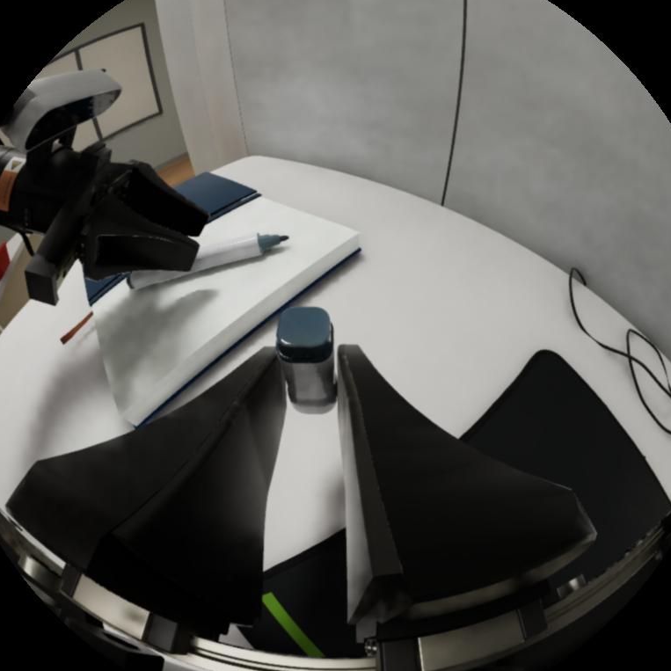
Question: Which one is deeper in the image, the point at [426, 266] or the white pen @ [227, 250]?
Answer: the point at [426, 266]

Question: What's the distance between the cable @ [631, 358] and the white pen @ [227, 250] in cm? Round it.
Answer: 33 centimetres

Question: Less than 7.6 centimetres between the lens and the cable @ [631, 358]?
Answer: no

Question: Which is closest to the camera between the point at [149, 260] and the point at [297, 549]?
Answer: the point at [297, 549]

